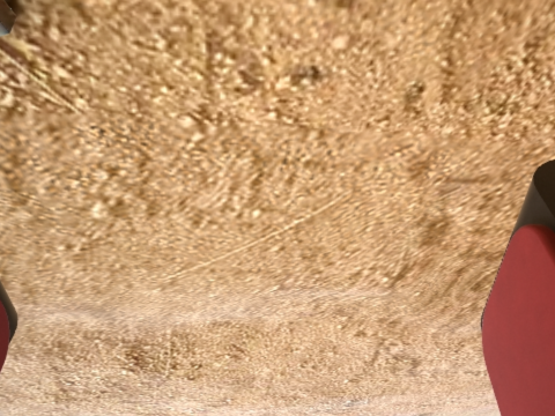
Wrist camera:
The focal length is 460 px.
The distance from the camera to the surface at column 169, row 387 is 58.5 cm.
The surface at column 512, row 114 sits 24.6 cm from the camera.
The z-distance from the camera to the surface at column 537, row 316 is 7.1 cm.
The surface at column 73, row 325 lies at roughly 42.5 cm from the camera.
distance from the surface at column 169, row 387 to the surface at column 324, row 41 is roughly 51.4 cm
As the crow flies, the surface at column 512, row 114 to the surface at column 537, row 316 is 20.7 cm.
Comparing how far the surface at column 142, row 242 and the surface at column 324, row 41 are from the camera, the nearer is the surface at column 324, row 41.
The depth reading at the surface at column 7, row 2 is 17.4 cm.
